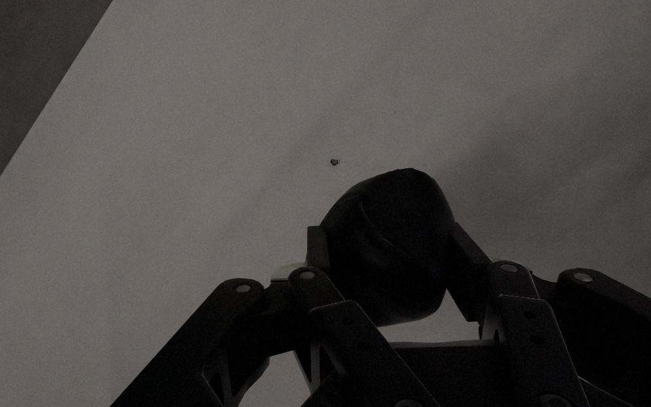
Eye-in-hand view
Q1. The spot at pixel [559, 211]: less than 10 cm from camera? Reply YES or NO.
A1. NO

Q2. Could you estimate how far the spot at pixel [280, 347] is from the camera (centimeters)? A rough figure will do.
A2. 12

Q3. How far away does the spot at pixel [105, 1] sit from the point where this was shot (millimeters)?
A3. 976

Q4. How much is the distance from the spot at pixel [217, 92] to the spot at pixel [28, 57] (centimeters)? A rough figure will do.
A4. 106

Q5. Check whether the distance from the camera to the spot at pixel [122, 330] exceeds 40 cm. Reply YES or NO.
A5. NO

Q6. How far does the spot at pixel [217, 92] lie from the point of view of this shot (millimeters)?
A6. 237

